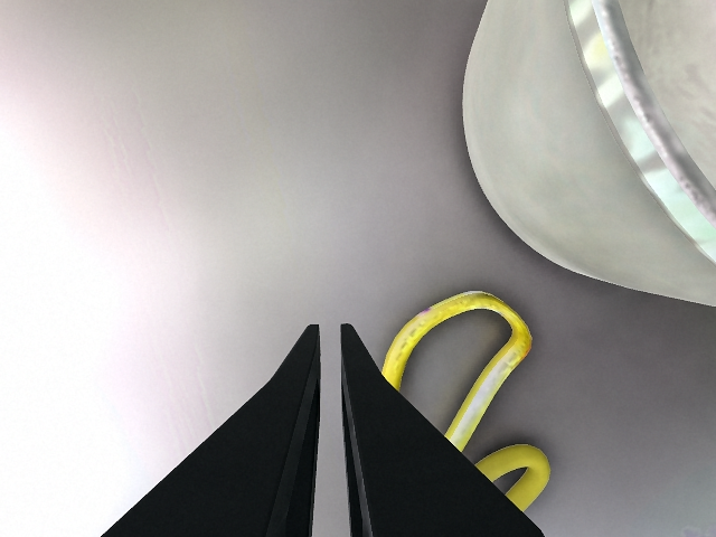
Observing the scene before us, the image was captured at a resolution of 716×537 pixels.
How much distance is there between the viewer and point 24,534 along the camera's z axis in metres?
0.169

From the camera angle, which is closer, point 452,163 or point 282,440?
point 282,440

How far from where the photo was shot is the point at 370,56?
0.573ft

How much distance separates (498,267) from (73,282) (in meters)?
0.180

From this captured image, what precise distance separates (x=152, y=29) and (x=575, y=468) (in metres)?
0.263

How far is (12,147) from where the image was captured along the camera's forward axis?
16.6 centimetres

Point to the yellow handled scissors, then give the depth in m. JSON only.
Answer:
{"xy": [463, 302], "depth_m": 0.168}

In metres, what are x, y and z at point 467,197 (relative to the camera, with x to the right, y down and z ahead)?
(0.048, -0.031, 0.178)

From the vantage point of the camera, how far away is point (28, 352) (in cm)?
16.8

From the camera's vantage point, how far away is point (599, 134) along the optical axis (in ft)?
0.279

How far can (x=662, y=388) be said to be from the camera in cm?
18.6

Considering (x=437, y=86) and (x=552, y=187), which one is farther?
(x=437, y=86)

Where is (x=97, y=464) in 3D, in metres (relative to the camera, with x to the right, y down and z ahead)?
(-0.109, 0.082, 0.171)

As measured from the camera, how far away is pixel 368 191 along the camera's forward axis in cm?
17.6

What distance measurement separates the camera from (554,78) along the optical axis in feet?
0.300

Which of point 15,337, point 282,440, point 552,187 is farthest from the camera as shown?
point 15,337

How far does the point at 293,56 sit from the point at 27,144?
115 mm

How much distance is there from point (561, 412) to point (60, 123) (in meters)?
0.247
